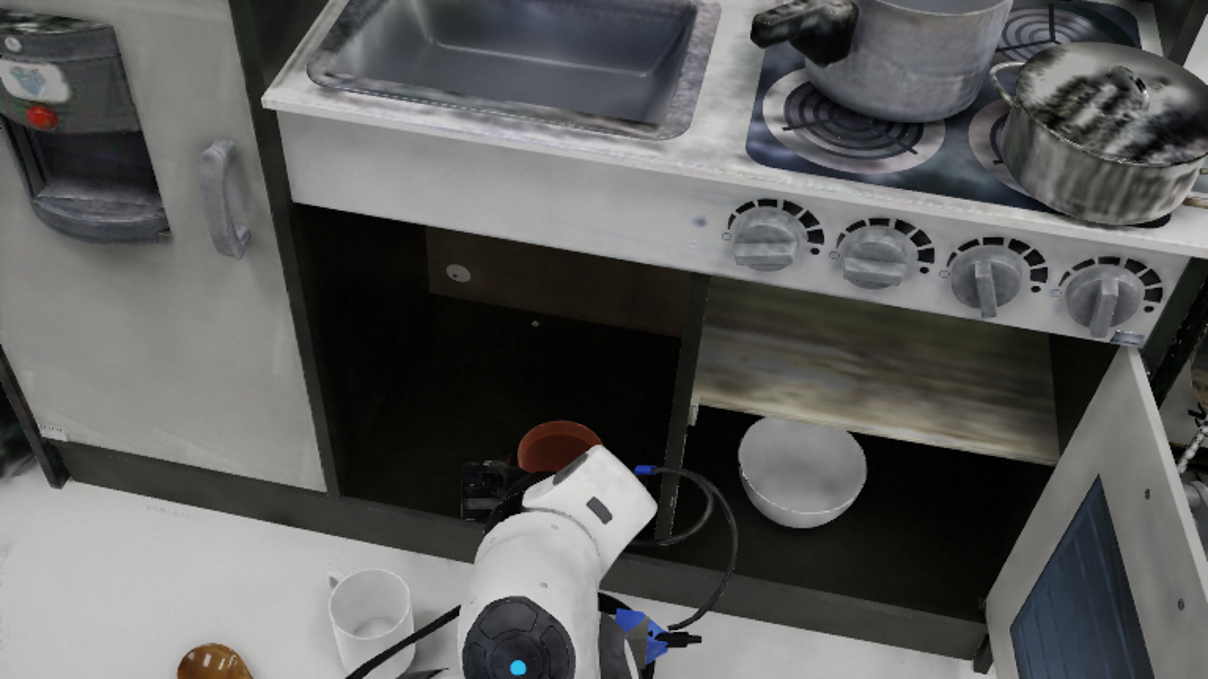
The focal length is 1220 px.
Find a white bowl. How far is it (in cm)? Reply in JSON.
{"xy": [834, 467], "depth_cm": 113.6}
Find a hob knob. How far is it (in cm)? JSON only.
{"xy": [1100, 297], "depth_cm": 75.1}
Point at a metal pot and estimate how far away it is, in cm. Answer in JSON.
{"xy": [1150, 192], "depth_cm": 70.1}
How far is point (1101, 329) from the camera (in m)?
0.764
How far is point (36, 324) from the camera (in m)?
1.012
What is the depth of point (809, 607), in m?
1.095
